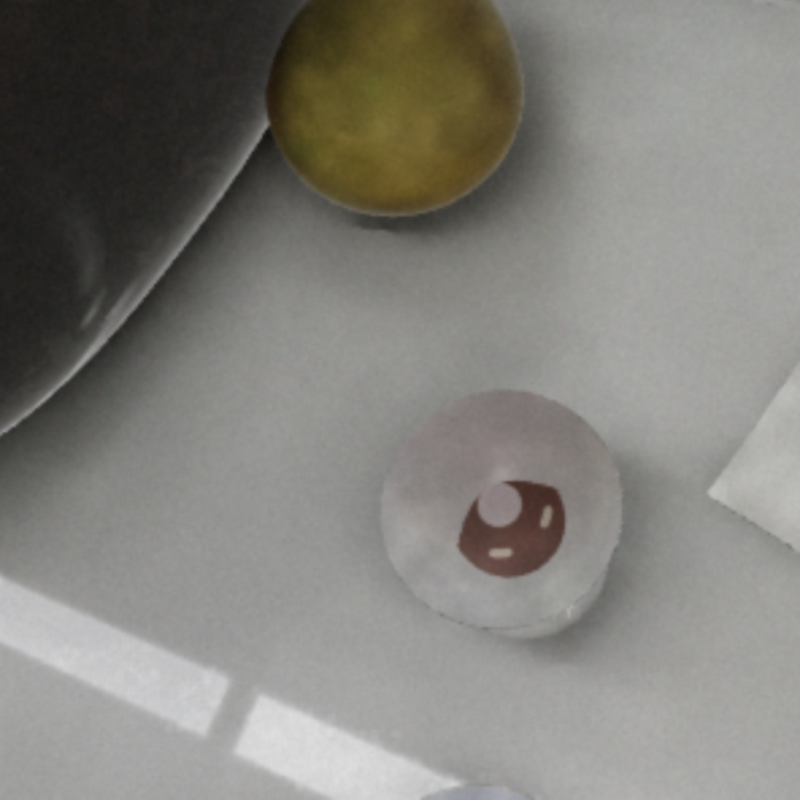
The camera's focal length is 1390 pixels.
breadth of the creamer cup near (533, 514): 5 centimetres
